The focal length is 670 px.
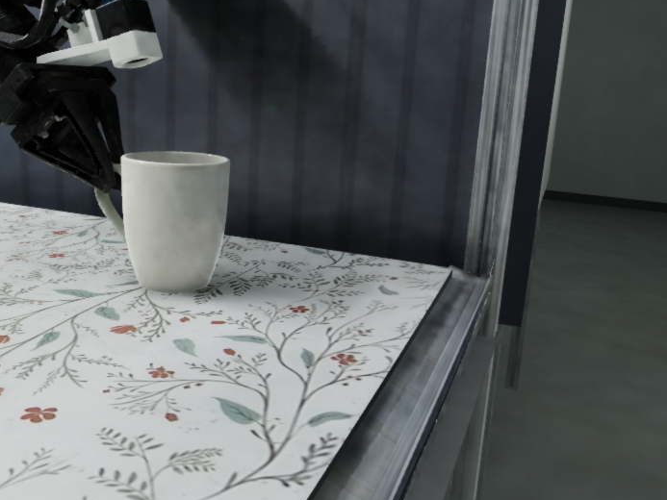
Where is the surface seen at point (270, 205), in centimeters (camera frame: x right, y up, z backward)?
(-7.4, 5.3, -79.6)

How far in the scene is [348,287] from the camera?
0.571m

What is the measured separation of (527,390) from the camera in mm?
2216

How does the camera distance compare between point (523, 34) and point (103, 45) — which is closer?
point (103, 45)

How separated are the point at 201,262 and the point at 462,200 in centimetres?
32.2

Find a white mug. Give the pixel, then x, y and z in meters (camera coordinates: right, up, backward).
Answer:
[173, 226], at (-0.118, 0.018, -0.500)

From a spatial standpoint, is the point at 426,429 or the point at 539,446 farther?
the point at 539,446

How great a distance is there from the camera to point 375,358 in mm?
428

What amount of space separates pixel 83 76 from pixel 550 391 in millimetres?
2002

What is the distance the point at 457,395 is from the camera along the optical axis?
0.567 metres

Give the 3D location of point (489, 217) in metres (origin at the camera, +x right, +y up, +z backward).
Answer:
(0.161, 0.033, -0.693)

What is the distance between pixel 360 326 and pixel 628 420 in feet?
6.102

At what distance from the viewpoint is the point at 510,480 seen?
1.695 meters

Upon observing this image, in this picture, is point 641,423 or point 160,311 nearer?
point 160,311

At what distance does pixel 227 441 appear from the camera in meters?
0.319

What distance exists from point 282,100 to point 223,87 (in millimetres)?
76

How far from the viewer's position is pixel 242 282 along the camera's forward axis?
566mm

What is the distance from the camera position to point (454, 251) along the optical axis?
0.741 m
